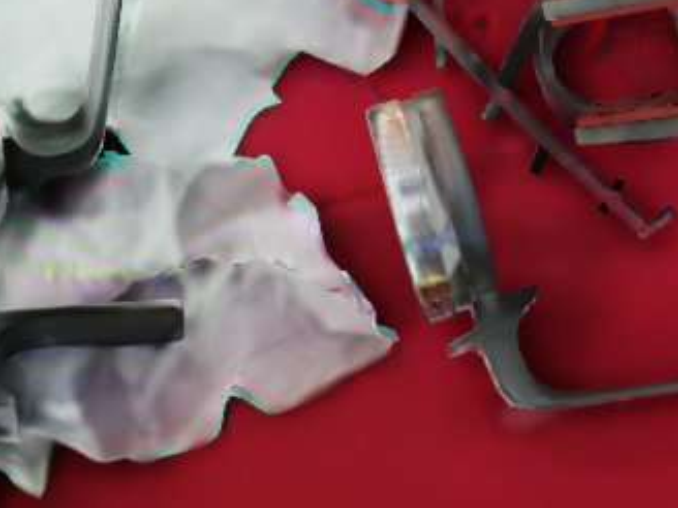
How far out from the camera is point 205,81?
49.0cm

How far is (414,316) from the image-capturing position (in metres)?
0.431

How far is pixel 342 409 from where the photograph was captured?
41.7 cm

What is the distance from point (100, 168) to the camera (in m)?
0.475

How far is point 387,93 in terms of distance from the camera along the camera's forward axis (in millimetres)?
482

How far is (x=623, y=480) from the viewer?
1.287 feet

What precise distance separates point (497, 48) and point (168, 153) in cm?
12.9

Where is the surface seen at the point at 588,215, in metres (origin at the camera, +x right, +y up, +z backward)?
(0.084, 0.013, -0.442)

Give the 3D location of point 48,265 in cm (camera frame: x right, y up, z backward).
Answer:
(-10.1, -0.4, -44.4)

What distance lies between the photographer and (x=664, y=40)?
47.6 cm

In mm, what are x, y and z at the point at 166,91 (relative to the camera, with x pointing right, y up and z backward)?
(-66, 62, -489)

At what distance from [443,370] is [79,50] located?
19.0 cm

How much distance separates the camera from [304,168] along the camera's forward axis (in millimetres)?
469

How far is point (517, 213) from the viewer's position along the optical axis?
0.446 m
